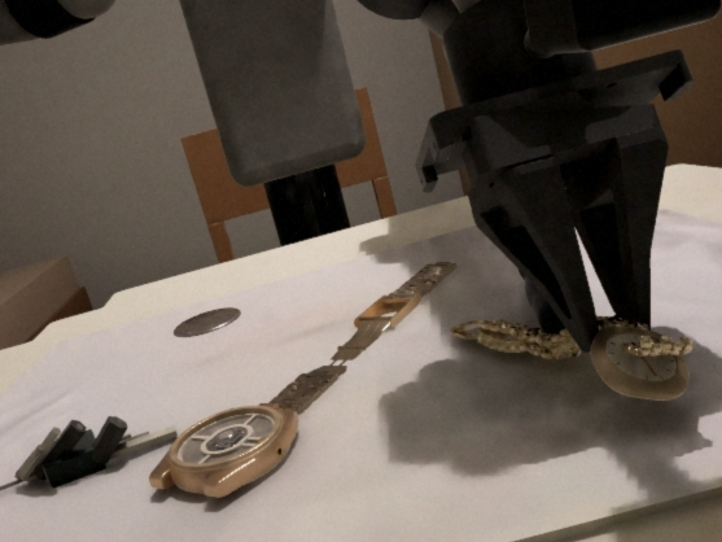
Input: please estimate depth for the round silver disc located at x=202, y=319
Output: ~523 millimetres.
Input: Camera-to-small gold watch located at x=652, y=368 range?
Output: ~256 millimetres.
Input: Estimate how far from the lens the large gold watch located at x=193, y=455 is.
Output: ~301 millimetres.
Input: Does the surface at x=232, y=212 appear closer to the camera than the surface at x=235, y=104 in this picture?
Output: Nope.
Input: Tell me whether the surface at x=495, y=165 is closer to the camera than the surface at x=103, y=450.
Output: Yep.
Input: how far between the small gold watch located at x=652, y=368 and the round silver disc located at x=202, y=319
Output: ~348 millimetres.
